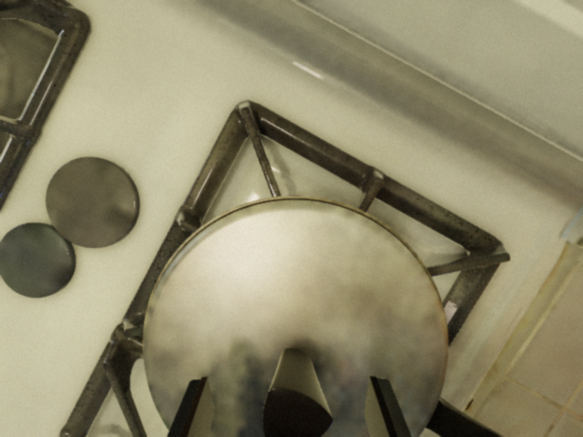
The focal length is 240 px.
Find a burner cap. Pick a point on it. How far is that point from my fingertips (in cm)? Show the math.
Where the fingertips would meet: pixel (290, 382), depth ≈ 9.5 cm
Burner cap: pixel (89, 212), depth ≈ 20.5 cm
Ahead = object depth - fingertip depth = 20.5 - 9.5 = 11.0 cm
Right of the fingertips ≈ -17.3 cm
Down from the fingertips ≈ -7.1 cm
Total distance = sqrt(ahead^2 + right^2 + down^2) = sqrt(11.0^2 + (-17.3)^2 + (-7.1)^2) = 21.7 cm
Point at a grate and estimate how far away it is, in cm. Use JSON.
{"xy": [65, 24], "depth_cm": 19.4}
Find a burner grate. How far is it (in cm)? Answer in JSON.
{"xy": [121, 362], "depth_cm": 19.9}
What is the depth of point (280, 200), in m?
0.122
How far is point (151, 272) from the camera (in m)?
0.205
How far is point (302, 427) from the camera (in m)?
0.082
